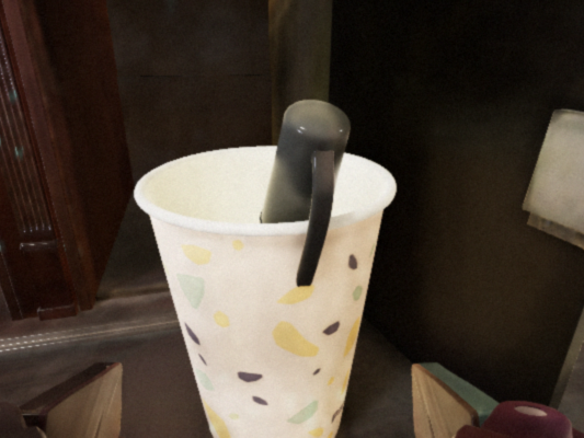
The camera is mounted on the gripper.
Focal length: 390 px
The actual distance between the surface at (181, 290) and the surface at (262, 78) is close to 37 centimetres.
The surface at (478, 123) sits 14 centimetres from the camera.
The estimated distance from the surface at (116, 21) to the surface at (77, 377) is 40 centimetres.
